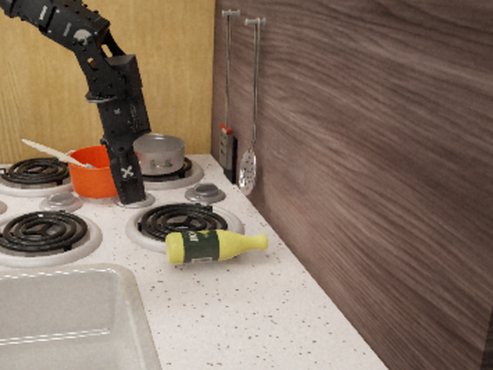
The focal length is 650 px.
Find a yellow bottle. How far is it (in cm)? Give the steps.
Position in the image: (190, 252)
Edge pixels: (165, 249), (267, 241)
Span in the image = sqrt((267 - 165)^2 + (249 - 241)^2) = 102 px
True span: about 10.9 cm
Depth = focal length * true span / span in the image = 650 * 10.9 / 102 = 69.5 cm
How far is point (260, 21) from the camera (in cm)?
74.0
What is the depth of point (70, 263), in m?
0.677
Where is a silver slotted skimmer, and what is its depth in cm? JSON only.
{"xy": [245, 180], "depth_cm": 82.5}
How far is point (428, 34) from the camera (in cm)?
43.1
